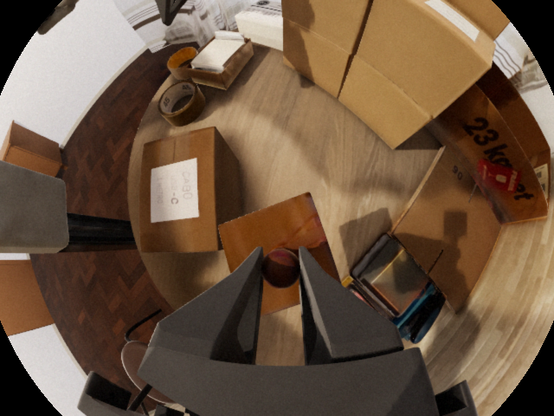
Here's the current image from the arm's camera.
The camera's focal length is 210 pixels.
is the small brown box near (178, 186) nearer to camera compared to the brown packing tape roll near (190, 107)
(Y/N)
Y
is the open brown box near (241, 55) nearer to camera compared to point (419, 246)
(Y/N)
N
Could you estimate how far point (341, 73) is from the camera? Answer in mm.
around 286mm
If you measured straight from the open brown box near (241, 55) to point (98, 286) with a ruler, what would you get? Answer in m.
around 1.820m
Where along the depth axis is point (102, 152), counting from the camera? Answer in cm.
around 125.7cm
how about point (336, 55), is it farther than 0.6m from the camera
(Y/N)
N
